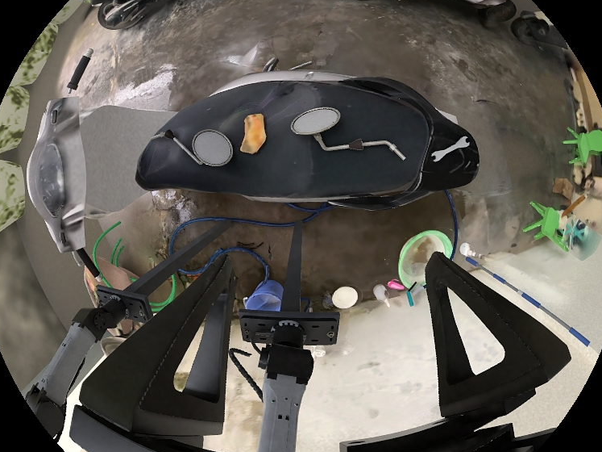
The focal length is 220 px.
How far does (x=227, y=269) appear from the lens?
0.087 meters

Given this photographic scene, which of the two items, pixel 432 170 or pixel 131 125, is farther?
pixel 131 125

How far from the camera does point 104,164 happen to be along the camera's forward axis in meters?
0.567

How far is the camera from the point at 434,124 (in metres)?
0.462

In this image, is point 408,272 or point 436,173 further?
point 408,272

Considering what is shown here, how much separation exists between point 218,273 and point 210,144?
54.9 centimetres

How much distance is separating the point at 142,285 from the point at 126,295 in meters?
0.089

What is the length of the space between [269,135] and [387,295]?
4.223ft

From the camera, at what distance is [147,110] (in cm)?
72.8

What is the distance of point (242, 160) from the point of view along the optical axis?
575 mm

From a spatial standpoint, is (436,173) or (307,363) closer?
(307,363)

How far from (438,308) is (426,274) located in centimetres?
1.9

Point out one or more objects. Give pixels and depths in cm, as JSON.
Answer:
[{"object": "silver scooter", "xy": [112, 160], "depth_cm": 61.3}, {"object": "round side mirror", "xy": [324, 118], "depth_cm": 46.5}, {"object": "orange sponge", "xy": [253, 134], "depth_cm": 52.3}, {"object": "blue segmented pole", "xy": [534, 303], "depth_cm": 74.1}]

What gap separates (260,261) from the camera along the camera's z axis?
1.460 m

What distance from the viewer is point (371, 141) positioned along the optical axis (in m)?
0.501

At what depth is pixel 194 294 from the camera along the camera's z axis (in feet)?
0.208

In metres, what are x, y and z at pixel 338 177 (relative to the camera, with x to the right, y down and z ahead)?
(0.098, -0.124, 0.563)

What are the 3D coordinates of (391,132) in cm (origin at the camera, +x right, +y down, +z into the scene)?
(22.4, -23.2, 49.2)
